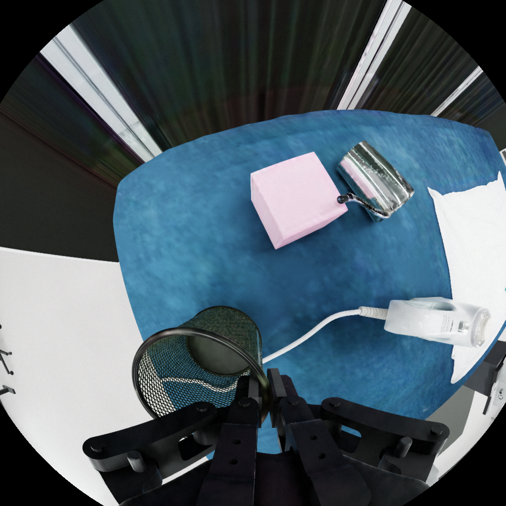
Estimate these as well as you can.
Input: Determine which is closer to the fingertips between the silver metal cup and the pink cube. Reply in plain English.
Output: It's the pink cube that's closer.
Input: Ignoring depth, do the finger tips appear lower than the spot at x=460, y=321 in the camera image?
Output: Yes.
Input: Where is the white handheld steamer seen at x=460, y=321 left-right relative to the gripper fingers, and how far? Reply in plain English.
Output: Estimate: 235 mm to the right.
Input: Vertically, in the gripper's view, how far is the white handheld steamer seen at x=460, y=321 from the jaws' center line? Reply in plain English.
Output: 6 mm up in the tool frame.
